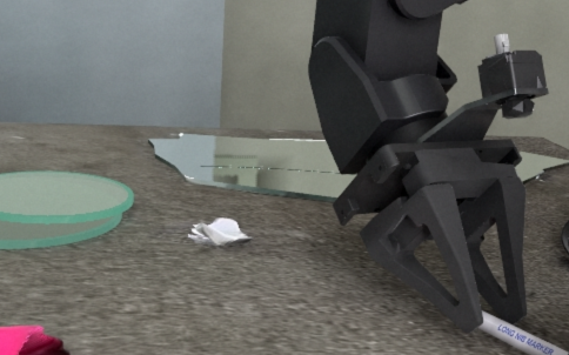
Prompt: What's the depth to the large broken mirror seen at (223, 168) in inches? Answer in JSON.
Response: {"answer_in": 35.1}

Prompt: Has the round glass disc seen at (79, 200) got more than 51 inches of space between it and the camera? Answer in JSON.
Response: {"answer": false}

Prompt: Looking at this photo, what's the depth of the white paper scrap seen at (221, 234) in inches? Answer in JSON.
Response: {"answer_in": 27.3}

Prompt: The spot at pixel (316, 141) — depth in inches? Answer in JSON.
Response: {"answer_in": 40.7}

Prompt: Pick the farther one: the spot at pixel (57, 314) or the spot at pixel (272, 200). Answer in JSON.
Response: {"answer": "spot at pixel (272, 200)"}

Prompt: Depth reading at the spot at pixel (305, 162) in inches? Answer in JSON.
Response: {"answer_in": 36.9}

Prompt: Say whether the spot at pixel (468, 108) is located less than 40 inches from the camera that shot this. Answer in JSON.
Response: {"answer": true}

